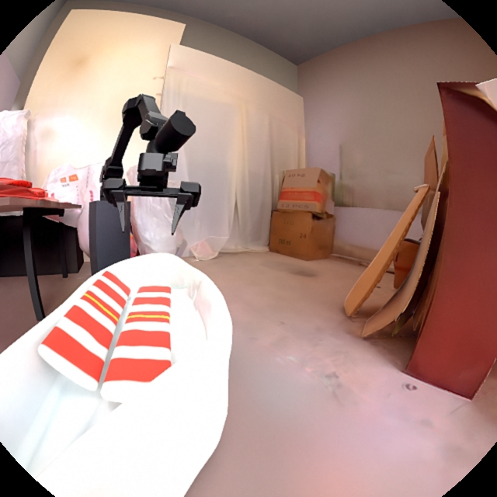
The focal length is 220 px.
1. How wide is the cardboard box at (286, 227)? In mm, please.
435
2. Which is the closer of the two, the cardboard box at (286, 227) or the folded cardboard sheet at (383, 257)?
folded cardboard sheet
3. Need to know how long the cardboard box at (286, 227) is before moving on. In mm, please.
640
